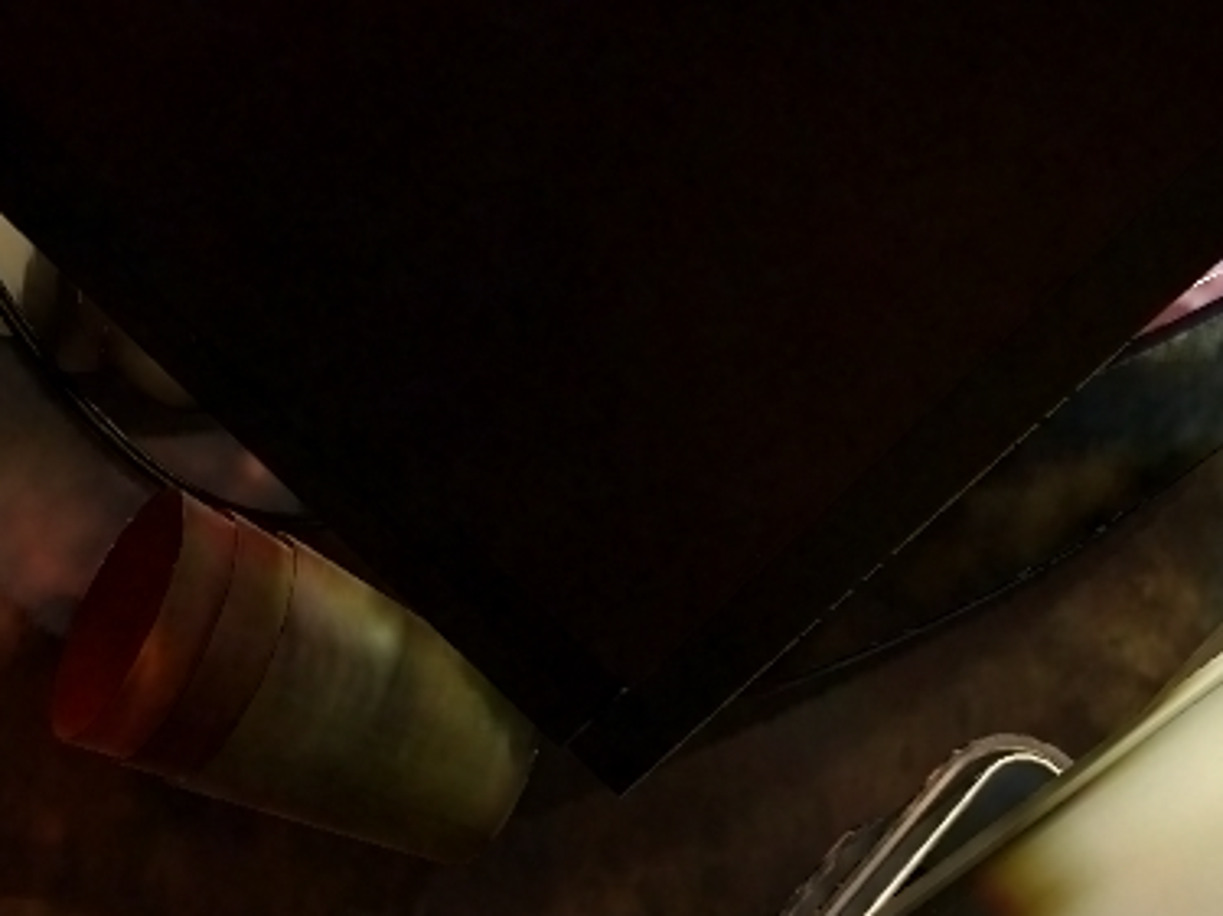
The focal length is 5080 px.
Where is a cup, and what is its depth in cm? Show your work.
Location: (151, 575)
Endpoints: (83, 746), (203, 505)
Apparent size = sqrt((203 - 83)**2 + (746 - 505)**2) = 269 px
Real size ~ 7.4 cm
Depth = focal length * real size / apparent size = 5080 * 7.4 / 269 = 139.7 cm
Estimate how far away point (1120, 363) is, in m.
1.40
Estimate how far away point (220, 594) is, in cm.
138.0
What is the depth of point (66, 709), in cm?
142.2
